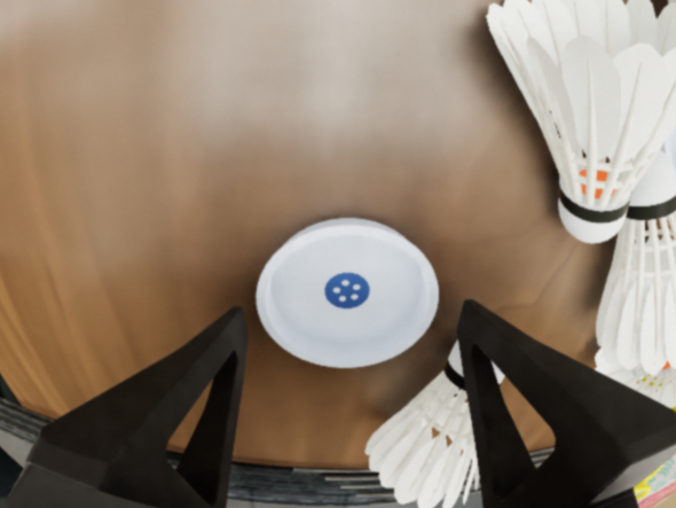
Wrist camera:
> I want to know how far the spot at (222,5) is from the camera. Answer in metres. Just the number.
0.075
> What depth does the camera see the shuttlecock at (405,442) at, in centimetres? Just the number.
12.8
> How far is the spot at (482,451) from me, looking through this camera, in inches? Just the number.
3.4
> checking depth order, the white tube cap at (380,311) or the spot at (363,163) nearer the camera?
spot at (363,163)
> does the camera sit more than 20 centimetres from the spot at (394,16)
No
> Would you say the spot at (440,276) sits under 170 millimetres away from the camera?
Yes
